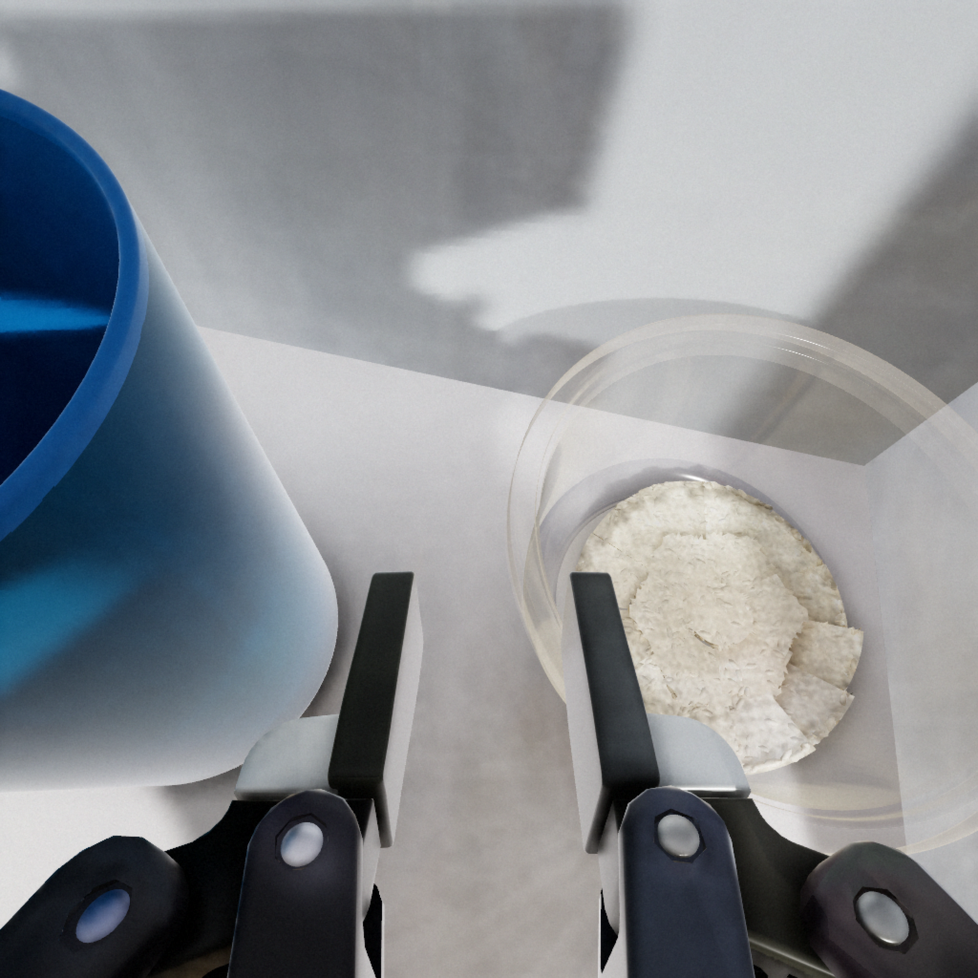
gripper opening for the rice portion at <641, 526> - 22 mm
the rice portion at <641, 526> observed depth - 217 mm
